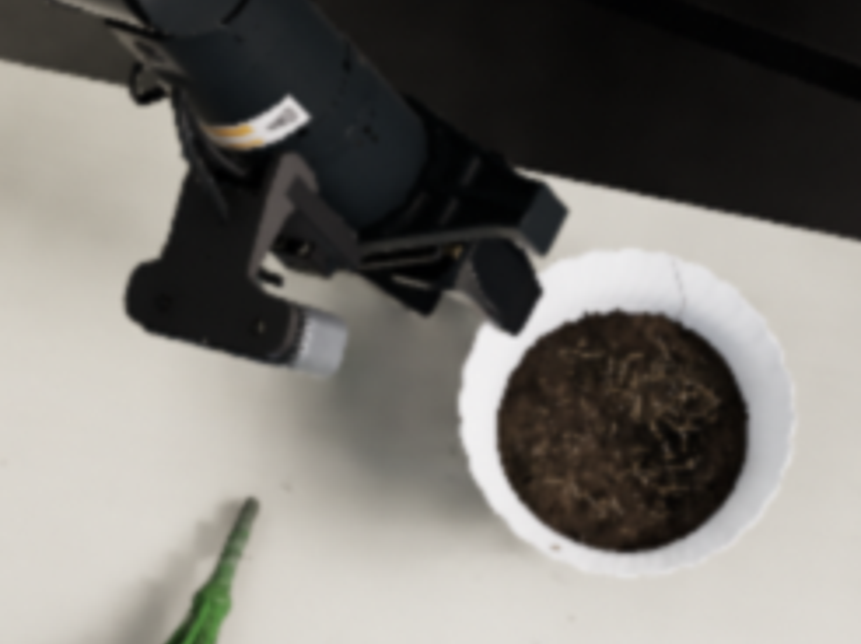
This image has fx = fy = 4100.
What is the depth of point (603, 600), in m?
1.573
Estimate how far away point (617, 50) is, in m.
2.224
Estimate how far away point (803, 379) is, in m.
1.598
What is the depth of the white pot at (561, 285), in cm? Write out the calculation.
Physical size ≈ 12.1 cm
Edge pixels: (511, 524), (746, 304)
Apparent size = √((746 − 511)² + (524 − 304)²) = 322 px
Depth = focal length × physical size / apparent size = 4100 × 12.1 / 322 = 154.1 cm
